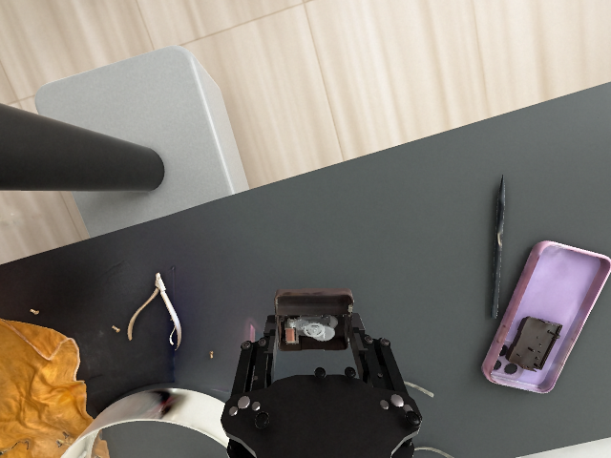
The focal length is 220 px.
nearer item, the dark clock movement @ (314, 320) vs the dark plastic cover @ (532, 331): dark clock movement
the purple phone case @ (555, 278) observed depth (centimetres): 23.6
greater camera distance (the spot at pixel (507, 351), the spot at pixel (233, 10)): spot at pixel (233, 10)
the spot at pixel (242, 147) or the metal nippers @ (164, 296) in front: metal nippers @ (164, 296)
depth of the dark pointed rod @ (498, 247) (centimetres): 22.7
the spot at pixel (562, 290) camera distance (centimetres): 23.8
